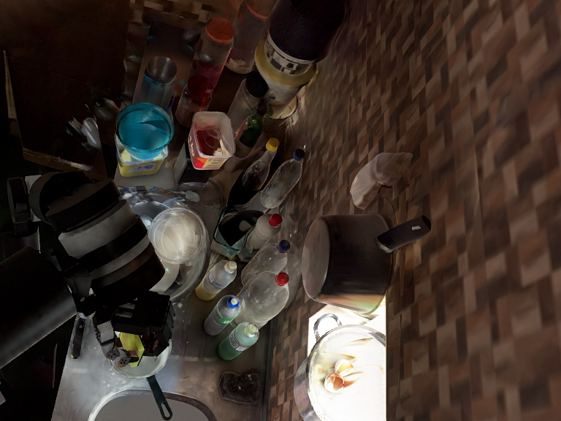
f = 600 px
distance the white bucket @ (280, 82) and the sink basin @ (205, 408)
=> 0.95 meters
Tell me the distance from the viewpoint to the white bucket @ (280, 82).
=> 1.77 meters
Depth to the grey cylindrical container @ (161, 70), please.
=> 1.80 meters
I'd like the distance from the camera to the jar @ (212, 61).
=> 1.89 meters
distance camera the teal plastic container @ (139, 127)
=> 1.74 meters
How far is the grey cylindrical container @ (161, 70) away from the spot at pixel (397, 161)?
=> 0.98 meters
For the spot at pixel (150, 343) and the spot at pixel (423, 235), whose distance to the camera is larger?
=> the spot at pixel (150, 343)
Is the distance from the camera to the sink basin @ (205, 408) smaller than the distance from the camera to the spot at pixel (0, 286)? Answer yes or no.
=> no
